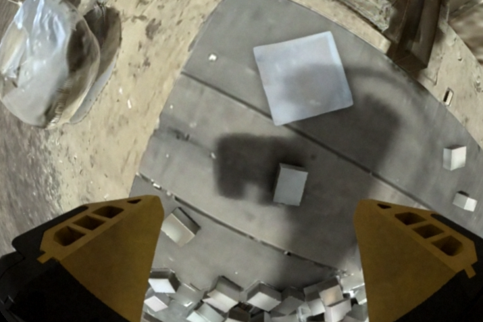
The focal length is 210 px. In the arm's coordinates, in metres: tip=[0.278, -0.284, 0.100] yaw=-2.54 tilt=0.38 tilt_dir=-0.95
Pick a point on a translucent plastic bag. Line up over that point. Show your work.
Translucent plastic bag: at (51, 69)
Spot straight below the gripper: (260, 160)
Offset right in the picture ≈ -0.284 m
Offset up in the picture ≈ 0.114 m
Picture right, in the arm's axes = (cos(yaw), sin(yaw)) = (cos(-2.54), sin(-2.54)) = (-0.824, -0.566)
Picture up, in the arm's axes = (-sin(yaw), cos(yaw)) = (0.566, -0.824)
Move = offset right * picture right + offset up * picture up = -0.284 * (-0.824, -0.566) + 0.114 * (0.566, -0.824) = (0.299, 0.067) m
Target = tip + move = (0.278, -0.284) + (0.299, 0.067) = (0.577, -0.217) m
Length of the move = sqrt(0.299^2 + 0.067^2) = 0.306 m
Lined up to begin with (within 0.02 m)? 0.306 >= 0.02, so no
